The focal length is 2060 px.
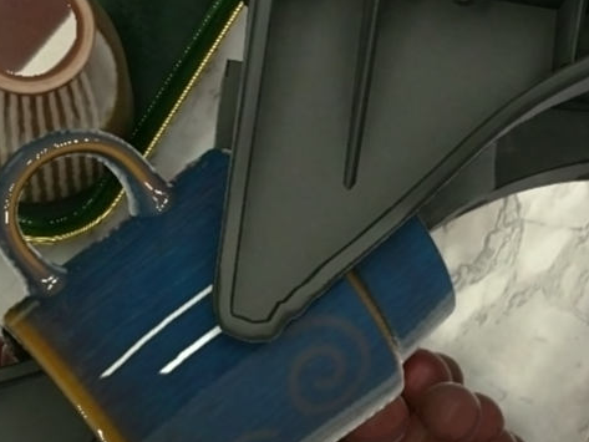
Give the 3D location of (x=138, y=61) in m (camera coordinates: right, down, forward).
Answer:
(-0.054, -0.056, 0.719)

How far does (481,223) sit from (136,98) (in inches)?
5.00

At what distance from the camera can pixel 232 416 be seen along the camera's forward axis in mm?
404

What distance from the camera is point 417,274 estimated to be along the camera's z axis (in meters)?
0.421

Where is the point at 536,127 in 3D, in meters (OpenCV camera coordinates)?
(0.057, -0.022, 0.493)

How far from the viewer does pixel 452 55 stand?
41.5 centimetres

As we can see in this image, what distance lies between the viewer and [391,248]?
1.370 ft

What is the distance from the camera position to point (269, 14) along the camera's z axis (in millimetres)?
397

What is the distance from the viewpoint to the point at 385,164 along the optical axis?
410 mm

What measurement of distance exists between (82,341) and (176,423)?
0.024 m

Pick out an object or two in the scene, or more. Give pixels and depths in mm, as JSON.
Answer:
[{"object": "dark blue mug", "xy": [155, 340], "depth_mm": 402}]

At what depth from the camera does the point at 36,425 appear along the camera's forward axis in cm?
43.1

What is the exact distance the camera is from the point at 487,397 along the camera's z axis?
26.40 inches

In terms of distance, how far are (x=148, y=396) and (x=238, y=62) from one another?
11.6cm

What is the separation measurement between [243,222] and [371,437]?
260mm
